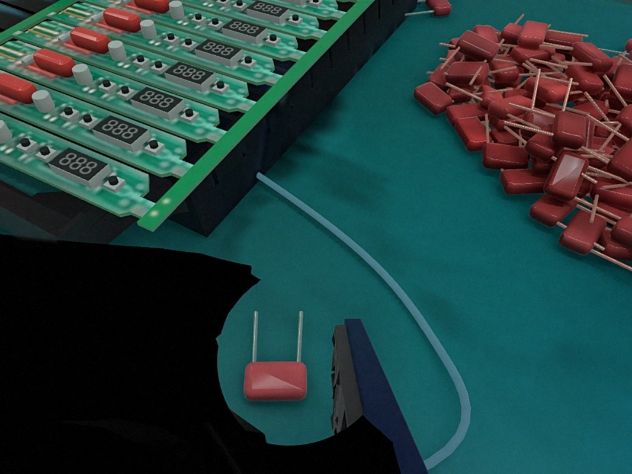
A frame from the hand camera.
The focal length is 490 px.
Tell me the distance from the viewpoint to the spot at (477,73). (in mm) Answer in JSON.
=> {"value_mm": 195}
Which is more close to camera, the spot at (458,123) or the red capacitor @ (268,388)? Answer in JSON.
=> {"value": "red capacitor @ (268,388)"}
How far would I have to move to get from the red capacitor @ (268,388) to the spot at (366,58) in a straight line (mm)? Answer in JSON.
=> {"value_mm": 165}
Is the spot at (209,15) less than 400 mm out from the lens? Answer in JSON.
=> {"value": true}
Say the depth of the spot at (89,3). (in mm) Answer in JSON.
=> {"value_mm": 203}
